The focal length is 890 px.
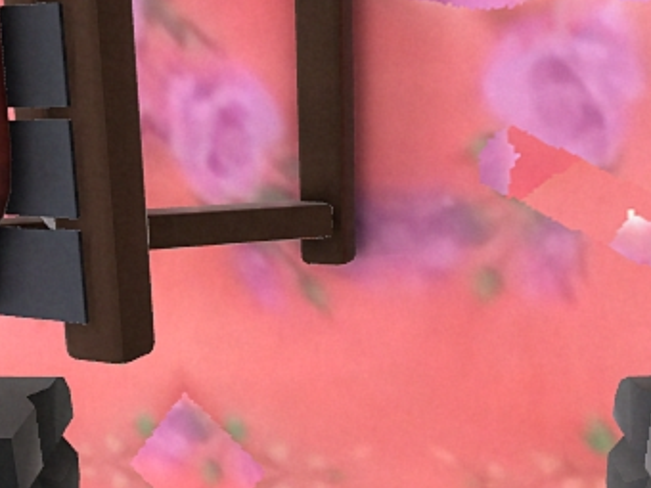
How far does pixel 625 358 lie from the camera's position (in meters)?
0.495

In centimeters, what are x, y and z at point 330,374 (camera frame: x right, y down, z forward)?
(0.3, 8.5, 57.2)

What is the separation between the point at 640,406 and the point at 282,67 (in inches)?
19.05

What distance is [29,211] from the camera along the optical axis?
1.113 ft

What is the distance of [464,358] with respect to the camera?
0.533 m

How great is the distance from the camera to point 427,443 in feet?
1.810

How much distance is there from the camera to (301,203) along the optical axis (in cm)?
52.4

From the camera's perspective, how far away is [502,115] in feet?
1.649

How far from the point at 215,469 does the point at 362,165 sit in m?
0.245

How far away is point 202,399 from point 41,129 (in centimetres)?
32.4

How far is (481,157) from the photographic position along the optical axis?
20.11 inches

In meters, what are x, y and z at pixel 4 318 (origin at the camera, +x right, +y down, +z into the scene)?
(-0.245, 0.057, 0.679)

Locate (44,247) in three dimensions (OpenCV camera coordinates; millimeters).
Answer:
(-107, 2, 339)

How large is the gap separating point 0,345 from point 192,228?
27.4 centimetres

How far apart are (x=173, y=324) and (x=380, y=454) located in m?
0.170

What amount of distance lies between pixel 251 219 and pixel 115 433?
243mm

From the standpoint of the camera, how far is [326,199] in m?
0.528

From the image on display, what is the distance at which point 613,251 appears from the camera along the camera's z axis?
1.603 ft
